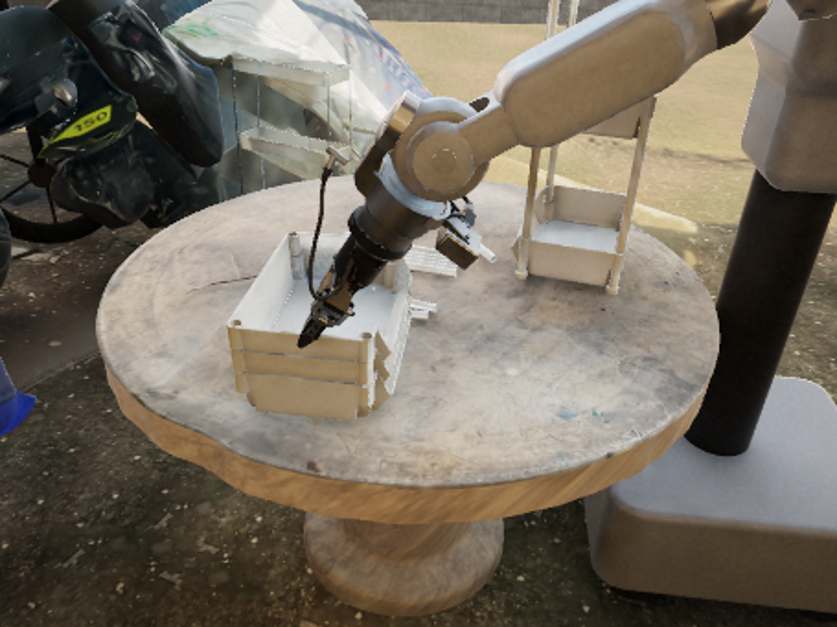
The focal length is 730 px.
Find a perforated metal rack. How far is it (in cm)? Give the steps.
Location: (298, 74)
Opposite edges: (290, 64), (290, 157)
Apparent size = 157 - 64 = 93 px
Actual size ~ 27.1 cm
Distance from the camera = focal length * actual size / apparent size = 730 * 27.1 / 93 = 212.7 cm
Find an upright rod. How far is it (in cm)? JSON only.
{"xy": [536, 166], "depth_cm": 114.4}
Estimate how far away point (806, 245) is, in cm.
116.4
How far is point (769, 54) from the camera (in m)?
1.07
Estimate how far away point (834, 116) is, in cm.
102.1
